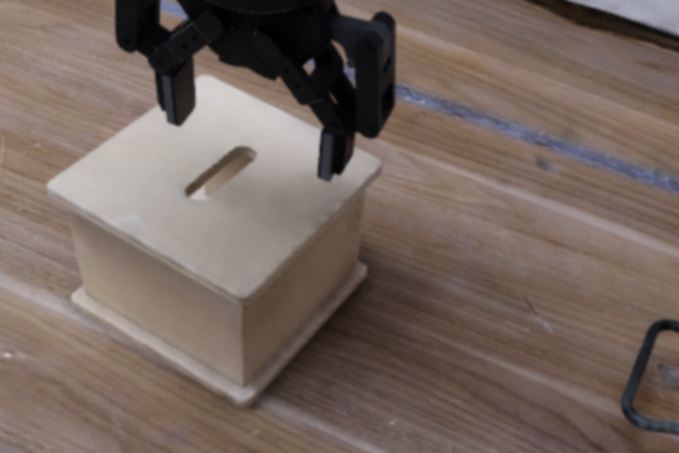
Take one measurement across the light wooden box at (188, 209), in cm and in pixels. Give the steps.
True span ~ 19.5 cm
Edge pixels: (91, 151), (343, 303)
Span in pixels = sqrt((343 - 91)**2 + (303 - 151)**2) = 294 px
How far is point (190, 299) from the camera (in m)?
0.543
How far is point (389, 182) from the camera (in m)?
0.742
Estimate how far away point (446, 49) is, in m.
0.881
